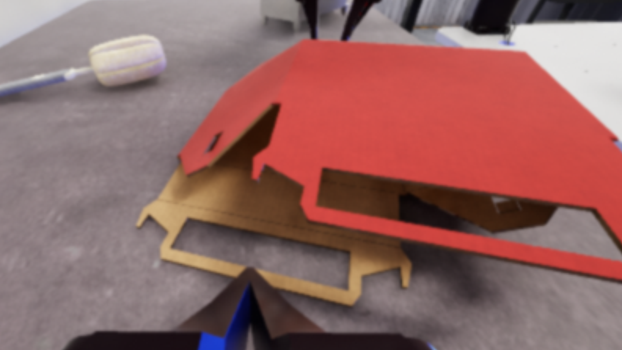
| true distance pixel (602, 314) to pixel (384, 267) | 11.7 centimetres |
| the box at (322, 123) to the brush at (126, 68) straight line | 31.4 centimetres |
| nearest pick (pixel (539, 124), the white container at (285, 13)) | pixel (539, 124) |
